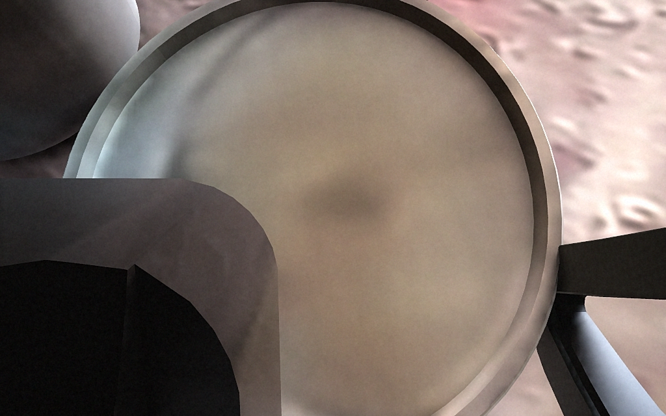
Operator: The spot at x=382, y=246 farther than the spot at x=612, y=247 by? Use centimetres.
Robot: 2.1
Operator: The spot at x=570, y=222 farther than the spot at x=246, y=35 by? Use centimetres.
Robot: 3.6
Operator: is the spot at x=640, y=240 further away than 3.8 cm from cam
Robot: yes
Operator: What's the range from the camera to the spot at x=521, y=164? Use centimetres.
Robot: 10.4
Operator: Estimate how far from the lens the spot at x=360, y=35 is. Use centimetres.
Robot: 11.2
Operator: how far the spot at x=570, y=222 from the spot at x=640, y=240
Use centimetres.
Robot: 8.1
